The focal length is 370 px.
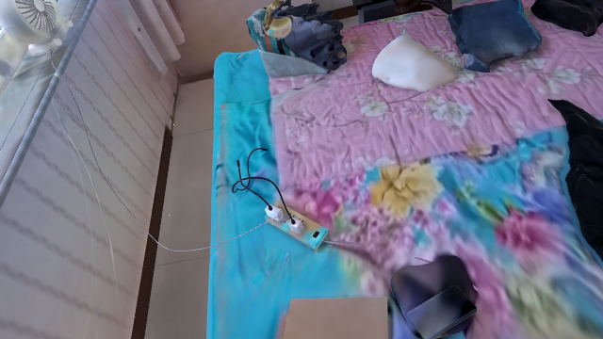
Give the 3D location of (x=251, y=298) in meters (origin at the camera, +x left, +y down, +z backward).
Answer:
(0.129, 0.331, -0.946)

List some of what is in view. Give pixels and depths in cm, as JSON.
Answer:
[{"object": "black gadget", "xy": [448, 301], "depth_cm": 82.2}, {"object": "cream garment", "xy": [422, 73], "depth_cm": 127.0}, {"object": "folded dark blue jeans", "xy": [485, 29], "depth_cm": 133.2}, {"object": "dark clothing", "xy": [323, 40], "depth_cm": 136.1}, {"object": "white charger", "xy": [294, 226], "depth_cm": 98.2}, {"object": "yellow garment", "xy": [270, 27], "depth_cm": 135.2}]

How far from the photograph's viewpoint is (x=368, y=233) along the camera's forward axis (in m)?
1.00

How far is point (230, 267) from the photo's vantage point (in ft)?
3.30

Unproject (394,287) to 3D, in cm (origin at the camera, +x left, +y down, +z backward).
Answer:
(-22.1, 28.2, -88.3)

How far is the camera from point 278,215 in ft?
3.34

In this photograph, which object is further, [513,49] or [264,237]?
[513,49]

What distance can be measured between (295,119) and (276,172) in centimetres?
23.9

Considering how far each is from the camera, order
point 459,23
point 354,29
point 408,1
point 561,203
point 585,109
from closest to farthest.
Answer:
point 561,203, point 585,109, point 459,23, point 354,29, point 408,1

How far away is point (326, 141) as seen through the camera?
121.2 centimetres

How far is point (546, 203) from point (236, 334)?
851mm

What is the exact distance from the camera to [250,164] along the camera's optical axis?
1.22 m

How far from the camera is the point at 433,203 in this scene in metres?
1.01

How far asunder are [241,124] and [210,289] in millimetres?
599

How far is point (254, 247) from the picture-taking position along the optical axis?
1.04 m

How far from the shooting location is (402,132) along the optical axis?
3.876 ft

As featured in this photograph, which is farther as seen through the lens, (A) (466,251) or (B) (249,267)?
(B) (249,267)

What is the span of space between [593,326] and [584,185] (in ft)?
1.13
